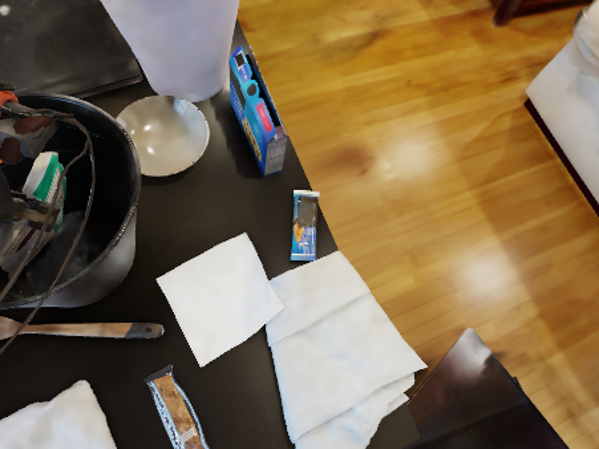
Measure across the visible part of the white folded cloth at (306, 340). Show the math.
Actual size ≈ 28.5 cm
Endpoints: (265, 285), (375, 432)
Size in pixels = √((375 - 265)² + (432 - 285)²) = 184 px
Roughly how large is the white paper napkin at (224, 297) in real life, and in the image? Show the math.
Actual size ≈ 15.9 cm
Endpoints: (178, 322), (266, 276)
Size in pixels = √((266 - 178)² + (322 - 276)²) = 99 px
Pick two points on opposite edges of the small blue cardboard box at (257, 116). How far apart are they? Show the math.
Actual size ≈ 23.5 cm
Endpoints: (232, 54), (281, 172)
Size in pixels = √((281 - 232)² + (172 - 54)²) = 128 px
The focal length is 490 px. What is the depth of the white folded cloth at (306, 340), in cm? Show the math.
Distance = focal length · actual size / size in pixels = 490 · 28.5 / 184 = 75.9 cm
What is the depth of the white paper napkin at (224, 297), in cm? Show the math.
Distance = focal length · actual size / size in pixels = 490 · 15.9 / 99 = 78.7 cm
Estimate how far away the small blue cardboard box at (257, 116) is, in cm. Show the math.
Distance = focal length · actual size / size in pixels = 490 · 23.5 / 128 = 90.0 cm
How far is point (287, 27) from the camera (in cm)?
210.4
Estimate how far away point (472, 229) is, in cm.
183.4
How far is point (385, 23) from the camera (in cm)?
222.5
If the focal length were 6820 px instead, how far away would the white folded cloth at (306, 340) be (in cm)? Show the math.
Distance = focal length · actual size / size in pixels = 6820 · 28.5 / 184 = 1056.4 cm
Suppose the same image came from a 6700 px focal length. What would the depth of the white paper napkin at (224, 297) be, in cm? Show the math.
Distance = focal length · actual size / size in pixels = 6700 · 15.9 / 99 = 1076.1 cm
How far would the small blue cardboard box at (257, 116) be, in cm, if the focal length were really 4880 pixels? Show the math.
Distance = focal length · actual size / size in pixels = 4880 · 23.5 / 128 = 895.9 cm
